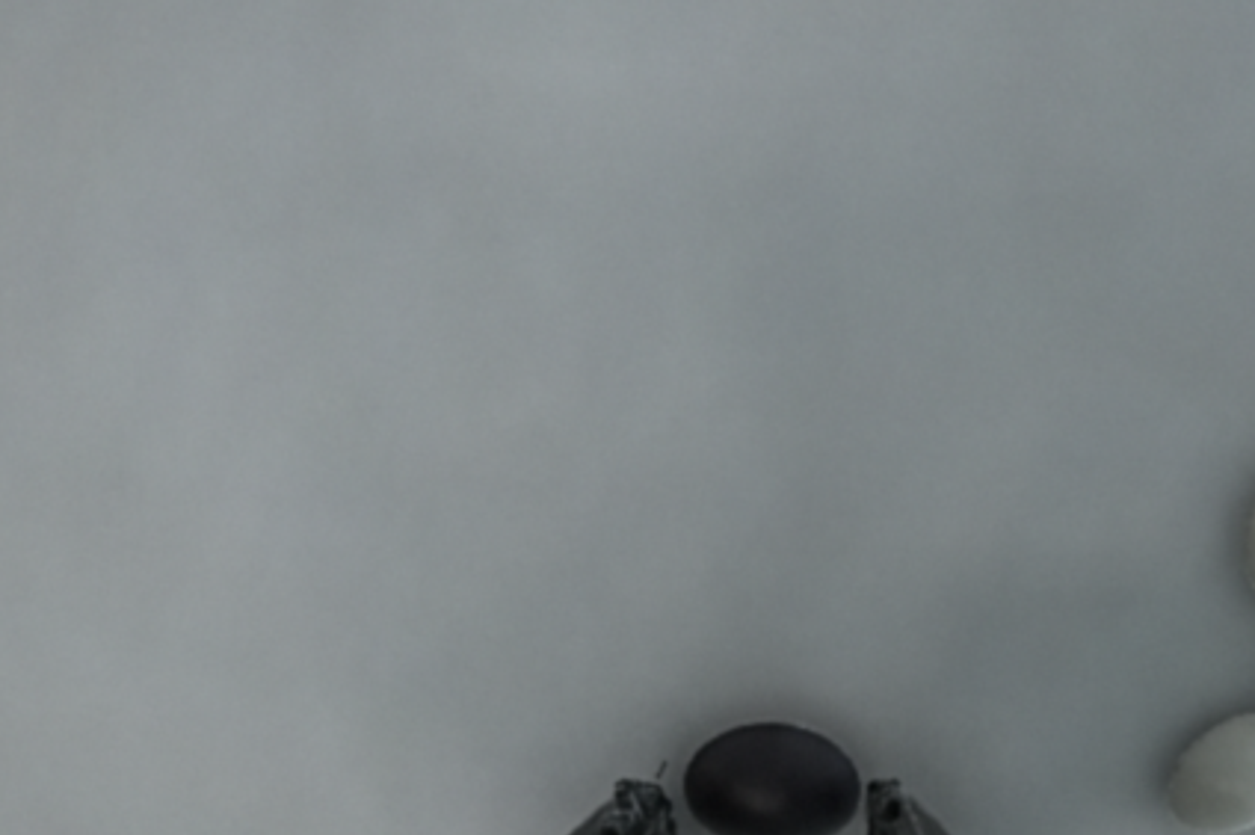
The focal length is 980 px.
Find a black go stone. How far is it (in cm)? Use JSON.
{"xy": [782, 797], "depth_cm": 9.1}
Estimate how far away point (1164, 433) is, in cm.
8.3
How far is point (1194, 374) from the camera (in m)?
0.08
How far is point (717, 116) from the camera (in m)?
0.07
